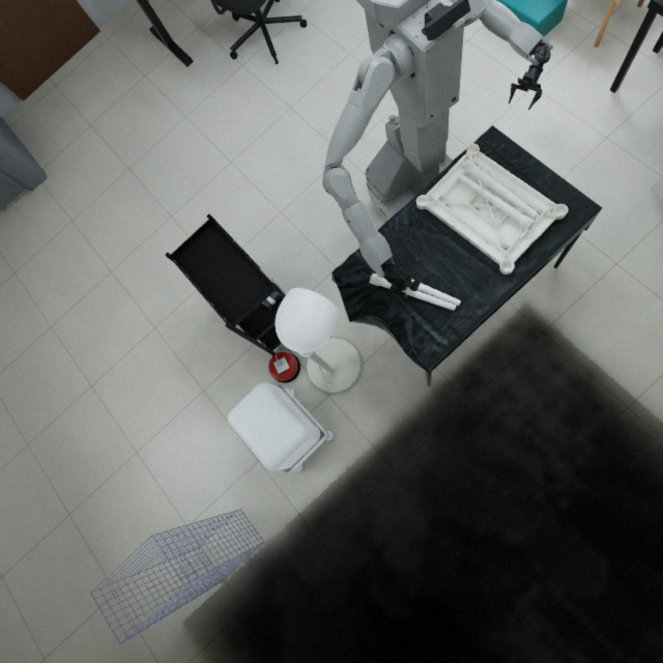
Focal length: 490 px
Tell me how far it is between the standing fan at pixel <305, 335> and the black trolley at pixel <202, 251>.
about 0.88 m
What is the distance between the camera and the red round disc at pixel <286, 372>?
about 3.05 m
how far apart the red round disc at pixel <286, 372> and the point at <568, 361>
about 1.67 m
